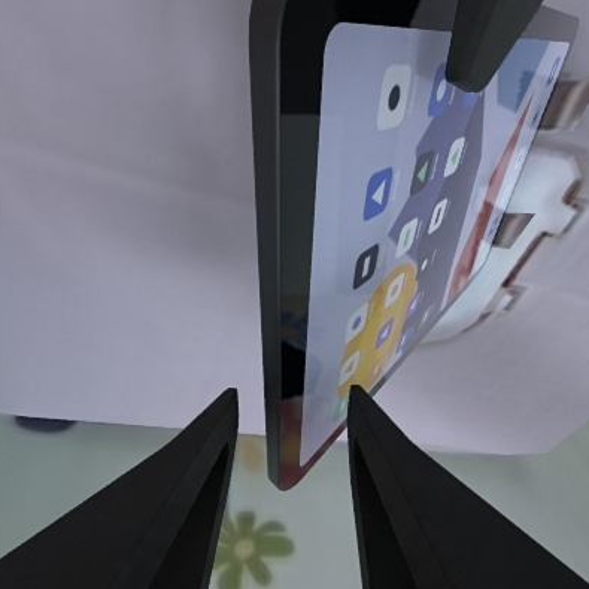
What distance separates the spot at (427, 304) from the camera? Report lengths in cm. roughly 15.8 centimeters
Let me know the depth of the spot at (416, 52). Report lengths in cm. roughly 6.6 centimeters
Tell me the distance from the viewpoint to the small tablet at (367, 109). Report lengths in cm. roughly 6.2 centimeters
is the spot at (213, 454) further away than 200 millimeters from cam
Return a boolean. false
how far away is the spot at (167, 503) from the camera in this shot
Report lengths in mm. roughly 57 millimeters
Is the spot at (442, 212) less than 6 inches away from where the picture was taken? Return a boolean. true
